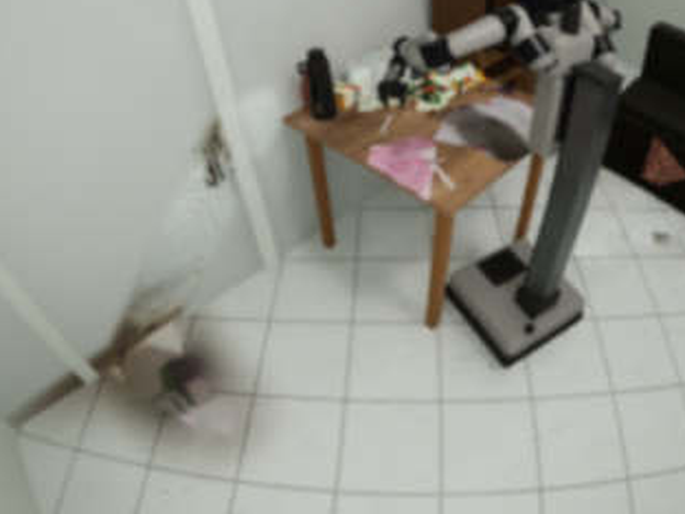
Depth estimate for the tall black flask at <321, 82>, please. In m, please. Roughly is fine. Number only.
1.7

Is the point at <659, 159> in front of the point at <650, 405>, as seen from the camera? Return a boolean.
false

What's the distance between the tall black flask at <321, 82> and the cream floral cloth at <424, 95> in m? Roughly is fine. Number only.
0.4

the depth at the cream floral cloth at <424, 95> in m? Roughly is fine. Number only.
1.8

